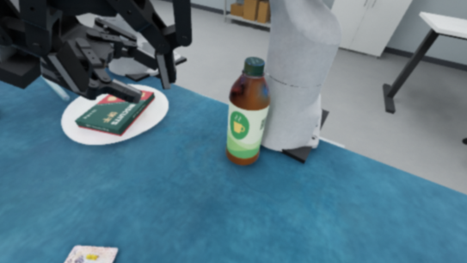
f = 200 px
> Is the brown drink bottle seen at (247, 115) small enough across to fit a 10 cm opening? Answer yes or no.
Yes
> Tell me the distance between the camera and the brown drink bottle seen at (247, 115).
29.2 cm
